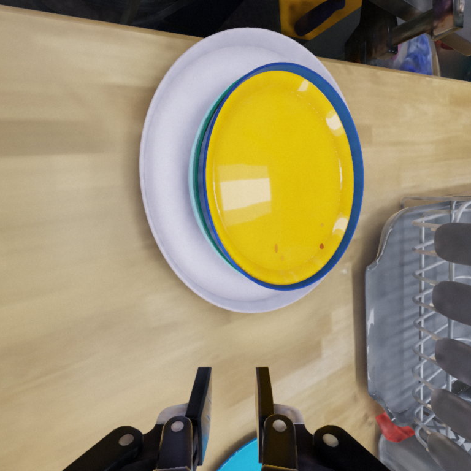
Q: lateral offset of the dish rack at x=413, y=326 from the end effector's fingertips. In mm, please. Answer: For the fingers to line up with the dish rack at x=413, y=326, the hand should shift 241 mm right.
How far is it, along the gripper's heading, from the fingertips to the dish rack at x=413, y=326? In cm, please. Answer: Looking down the gripper's axis, the fingertips are behind the dish rack at x=413, y=326 by 24.2 cm.
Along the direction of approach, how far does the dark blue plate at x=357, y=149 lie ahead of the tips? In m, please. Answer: Along the tool axis, the dark blue plate at x=357, y=149 sits beyond the tool tip by 0.155 m.
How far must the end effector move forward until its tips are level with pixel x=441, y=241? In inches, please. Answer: Along where the gripper points, the separation between its tips and pixel x=441, y=241 is 5.6 in.
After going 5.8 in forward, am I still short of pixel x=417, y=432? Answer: yes
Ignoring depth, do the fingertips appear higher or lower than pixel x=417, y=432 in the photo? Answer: The fingertips are higher in the photo.
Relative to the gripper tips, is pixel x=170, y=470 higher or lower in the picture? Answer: Pixel x=170, y=470 is lower in the picture.
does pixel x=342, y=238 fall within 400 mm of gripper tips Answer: yes
